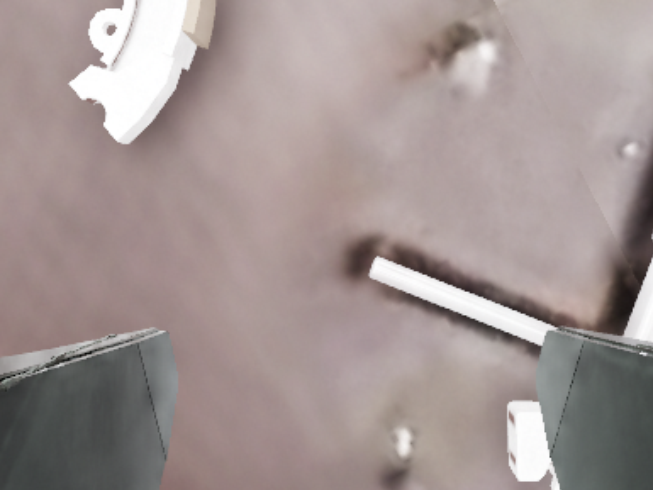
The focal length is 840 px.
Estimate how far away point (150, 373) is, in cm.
11.2
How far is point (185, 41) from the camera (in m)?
0.234
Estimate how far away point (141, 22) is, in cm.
23.4
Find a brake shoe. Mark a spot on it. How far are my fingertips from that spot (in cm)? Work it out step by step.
Where the fingertips would meet: pixel (355, 319), depth ≈ 12.4 cm
Brake shoe: pixel (155, 19), depth ≈ 23.4 cm
Ahead = object depth - fingertip depth = 23.4 - 12.4 = 11.0 cm
Right of the fingertips ≈ -5.4 cm
Down from the fingertips ≈ -7.5 cm
Total distance = √(ahead² + right² + down²) = √(11.0² + (-5.4)² + (-7.5)²) = 14.4 cm
